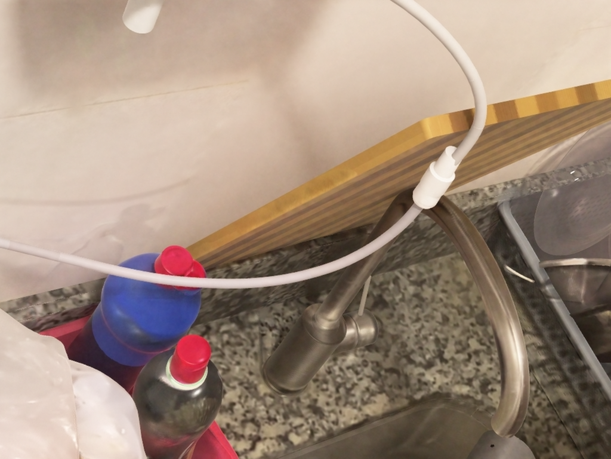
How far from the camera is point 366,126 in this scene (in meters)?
0.988

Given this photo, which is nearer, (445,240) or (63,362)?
(63,362)

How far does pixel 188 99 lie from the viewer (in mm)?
817

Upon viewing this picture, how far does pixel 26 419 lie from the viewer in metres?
0.722

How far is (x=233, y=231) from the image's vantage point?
864 mm

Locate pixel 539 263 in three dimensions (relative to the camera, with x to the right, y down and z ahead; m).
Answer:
(0.248, 0.036, 1.223)

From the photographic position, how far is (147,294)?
0.862 meters

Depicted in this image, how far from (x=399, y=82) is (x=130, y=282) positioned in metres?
0.276

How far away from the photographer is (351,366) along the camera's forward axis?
3.850 feet

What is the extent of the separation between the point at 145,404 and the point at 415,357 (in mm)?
446

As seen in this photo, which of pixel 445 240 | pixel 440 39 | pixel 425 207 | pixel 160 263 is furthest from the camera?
pixel 445 240

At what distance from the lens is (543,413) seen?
1.236 meters

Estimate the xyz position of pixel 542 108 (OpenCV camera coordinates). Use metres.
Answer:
(0.149, -0.076, 0.722)

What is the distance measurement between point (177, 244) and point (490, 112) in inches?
15.37

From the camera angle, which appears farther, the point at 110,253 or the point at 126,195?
the point at 110,253

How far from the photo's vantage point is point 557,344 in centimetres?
122.9

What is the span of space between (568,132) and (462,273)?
42.8 cm
